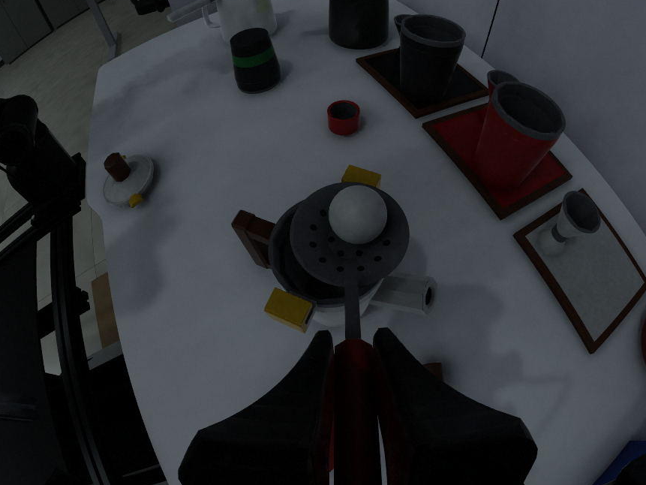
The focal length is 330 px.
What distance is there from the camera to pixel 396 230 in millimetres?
159

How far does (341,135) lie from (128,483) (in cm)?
49.3

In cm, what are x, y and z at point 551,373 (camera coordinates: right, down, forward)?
(19.5, 11.2, 22.2)

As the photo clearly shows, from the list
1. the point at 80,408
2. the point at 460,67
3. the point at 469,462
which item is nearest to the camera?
the point at 469,462

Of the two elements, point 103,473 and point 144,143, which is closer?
point 103,473

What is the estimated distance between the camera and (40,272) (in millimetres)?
1187

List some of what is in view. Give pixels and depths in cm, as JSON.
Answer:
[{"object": "white mat", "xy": [587, 281], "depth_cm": 24.7}, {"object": "black tin", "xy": [425, 56], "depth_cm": 29.6}, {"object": "ring-shaped strainer", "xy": [200, 4], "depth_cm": 37.9}, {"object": "red mat", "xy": [467, 132], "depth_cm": 33.7}, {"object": "red tin", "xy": [518, 113], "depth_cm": 26.9}, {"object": "white lid", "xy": [137, 169], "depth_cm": 33.1}]

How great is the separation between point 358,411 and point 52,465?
18.05 inches

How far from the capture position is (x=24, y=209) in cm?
42.8

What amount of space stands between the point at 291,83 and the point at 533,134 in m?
0.305

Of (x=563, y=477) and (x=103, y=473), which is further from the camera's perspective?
(x=103, y=473)

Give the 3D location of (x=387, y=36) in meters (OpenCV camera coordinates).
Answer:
(0.092, -0.313, 0.429)

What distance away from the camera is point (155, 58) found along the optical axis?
48.6 centimetres

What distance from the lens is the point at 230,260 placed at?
11.57 inches

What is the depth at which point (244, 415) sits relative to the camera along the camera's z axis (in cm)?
6.0

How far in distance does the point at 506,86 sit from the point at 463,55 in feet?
0.766

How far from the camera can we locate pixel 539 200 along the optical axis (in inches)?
11.75

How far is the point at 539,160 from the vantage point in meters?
0.248
